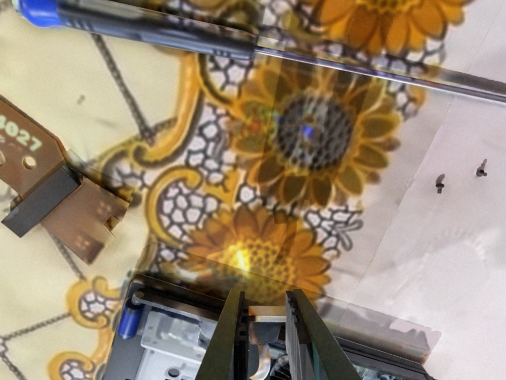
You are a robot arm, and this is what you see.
Can you confirm the orange flex cable at (86, 216) lies to the right of the end effector? Answer in JSON.
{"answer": false}
vertical offset of the orange flex cable at (86, 216) from the tool axis in the tool frame? In millimetres, please. Answer in JSON. Use signs: + is up.
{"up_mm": 42}
Tell me whether the jaws would still fall short of the orange flex cable at (86, 216) once pushed 38 mm along their axis. Answer in JSON.
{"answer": false}
